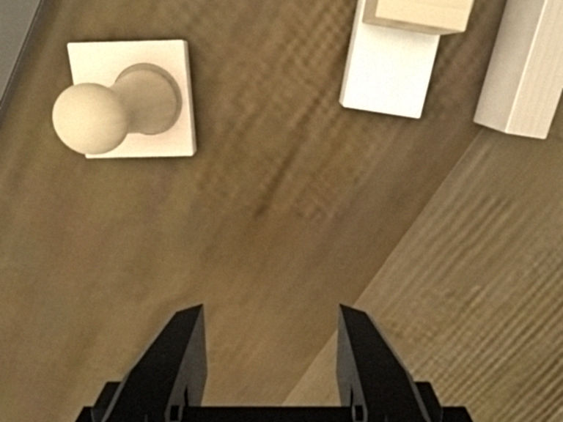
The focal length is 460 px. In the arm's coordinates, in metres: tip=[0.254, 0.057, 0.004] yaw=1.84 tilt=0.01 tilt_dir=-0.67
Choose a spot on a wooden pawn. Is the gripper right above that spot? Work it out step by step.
Wooden pawn: pixel (149, 104)
Where the gripper would land: (278, 263)
Offset right in the image ≈ -0.044 m
Offset up in the image ≈ 0.075 m
Image right, in the arm's axes = (cos(yaw), sin(yaw)) = (cos(1.84), sin(1.84)) = (-0.266, 0.964)
Image up, in the arm's axes = (-sin(yaw), cos(yaw)) = (-0.964, -0.266)
Move = offset right × image right + offset up × image up = -0.044 × (-0.266, 0.964) + 0.075 × (-0.964, -0.266) = (-0.061, -0.062) m
Target = tip + move = (0.254, 0.057) + (-0.061, -0.062) = (0.193, -0.005) m
Distance to move = √((-0.061)² + (-0.062)²) = 0.087 m
Lined up (within 0.02 m)? 0.087 ≥ 0.02, so no
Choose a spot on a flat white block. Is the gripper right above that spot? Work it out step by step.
Flat white block: pixel (382, 76)
Where the gripper would land: (278, 263)
Offset right in the image ≈ 0.039 m
Offset up in the image ≈ 0.084 m
Image right, in the arm's axes = (cos(yaw), sin(yaw)) = (cos(1.84), sin(1.84)) = (-0.266, 0.964)
Image up, in the arm's axes = (-sin(yaw), cos(yaw)) = (-0.964, -0.266)
Move = offset right × image right + offset up × image up = 0.039 × (-0.266, 0.964) + 0.084 × (-0.964, -0.266) = (-0.091, 0.015) m
Target = tip + move = (0.254, 0.057) + (-0.091, 0.015) = (0.163, 0.072) m
Distance to move = √((-0.091)² + 0.015²) = 0.092 m
Lined up (within 0.02 m)? 0.092 ≥ 0.02, so no
